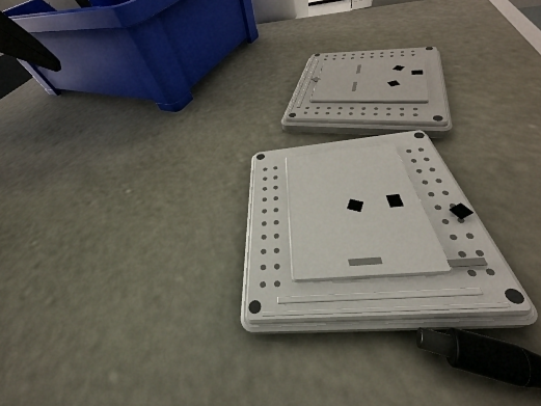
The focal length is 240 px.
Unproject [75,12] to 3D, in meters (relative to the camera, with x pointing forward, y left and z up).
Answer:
(0.144, 0.117, 0.114)

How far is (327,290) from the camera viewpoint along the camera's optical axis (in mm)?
80

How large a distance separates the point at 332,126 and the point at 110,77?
0.580 ft

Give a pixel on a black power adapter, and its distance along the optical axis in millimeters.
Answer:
[504, 362], 60 millimeters

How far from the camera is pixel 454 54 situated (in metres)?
0.164

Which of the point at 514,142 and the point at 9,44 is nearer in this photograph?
the point at 514,142

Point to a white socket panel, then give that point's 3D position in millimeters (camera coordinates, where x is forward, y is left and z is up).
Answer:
(411, 229), at (85, -49, -9)

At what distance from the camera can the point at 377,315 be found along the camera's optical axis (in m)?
0.073

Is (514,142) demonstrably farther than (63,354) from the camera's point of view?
Yes

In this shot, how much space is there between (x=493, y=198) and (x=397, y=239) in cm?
4.8

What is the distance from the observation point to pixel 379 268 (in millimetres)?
79

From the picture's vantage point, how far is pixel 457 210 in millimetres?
87

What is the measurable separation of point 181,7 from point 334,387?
22.2 centimetres

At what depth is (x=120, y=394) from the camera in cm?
7.9

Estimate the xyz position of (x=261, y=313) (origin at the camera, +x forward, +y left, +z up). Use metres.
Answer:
(0.079, 0.003, -0.035)

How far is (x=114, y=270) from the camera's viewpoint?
0.108 metres

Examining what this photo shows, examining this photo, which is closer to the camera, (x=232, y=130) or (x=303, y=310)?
(x=303, y=310)

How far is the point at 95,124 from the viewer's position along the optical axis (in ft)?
0.640

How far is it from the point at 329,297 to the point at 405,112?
0.103 meters
